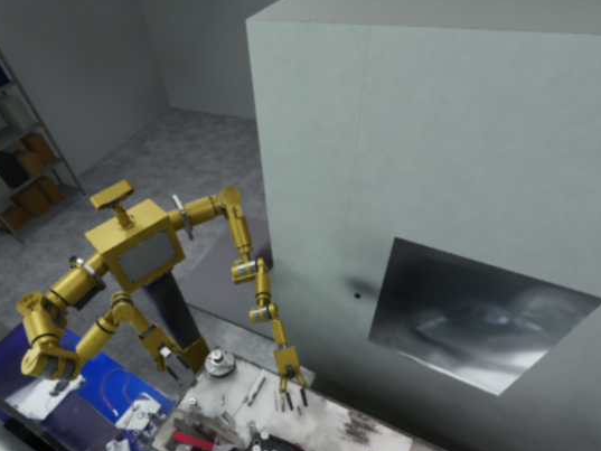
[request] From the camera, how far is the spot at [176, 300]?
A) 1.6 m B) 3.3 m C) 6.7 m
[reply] A) 1.6 m
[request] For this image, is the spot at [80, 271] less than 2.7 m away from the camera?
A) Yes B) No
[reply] A) Yes
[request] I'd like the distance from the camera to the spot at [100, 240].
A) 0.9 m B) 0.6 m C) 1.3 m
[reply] C) 1.3 m
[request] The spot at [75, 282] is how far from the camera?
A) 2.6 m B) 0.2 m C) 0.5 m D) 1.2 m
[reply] D) 1.2 m
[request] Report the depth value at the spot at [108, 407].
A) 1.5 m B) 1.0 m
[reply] A) 1.5 m
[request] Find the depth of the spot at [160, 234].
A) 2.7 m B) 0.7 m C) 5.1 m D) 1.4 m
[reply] D) 1.4 m
